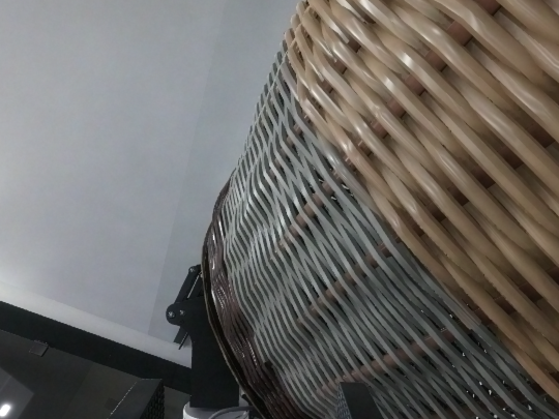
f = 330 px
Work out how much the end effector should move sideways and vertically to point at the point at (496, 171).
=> 7.2 centimeters right, 6.9 centimeters up
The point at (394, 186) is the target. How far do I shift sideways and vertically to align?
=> 5.0 centimeters right, 6.5 centimeters up
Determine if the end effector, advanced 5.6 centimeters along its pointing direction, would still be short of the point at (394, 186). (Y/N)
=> N
